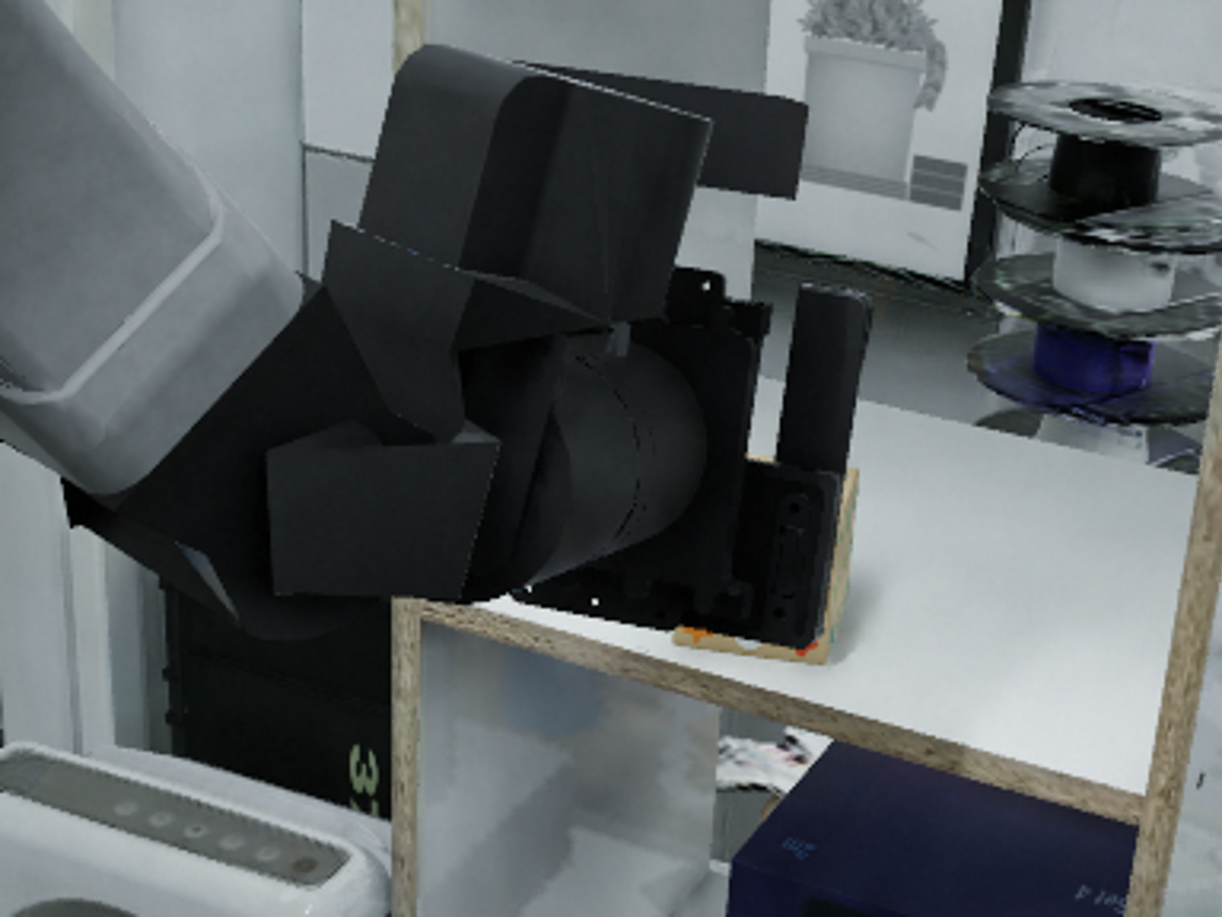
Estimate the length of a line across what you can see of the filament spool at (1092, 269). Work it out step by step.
Real span ≈ 17.5 cm
Edge pixels: (983, 265), (1195, 274)
Span in the image = √((1195 - 983)² + (274 - 265)²) = 212 px
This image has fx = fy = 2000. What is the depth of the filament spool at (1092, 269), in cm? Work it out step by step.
Distance from the camera = focal length × real span / span in the image = 2000 × 17.5 / 212 = 165.1 cm
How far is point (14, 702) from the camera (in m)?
2.034
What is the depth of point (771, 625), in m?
0.560
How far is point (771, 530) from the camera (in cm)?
56.0
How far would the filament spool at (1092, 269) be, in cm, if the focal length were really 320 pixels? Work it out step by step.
Distance from the camera = focal length × real span / span in the image = 320 × 17.5 / 212 = 26.4 cm
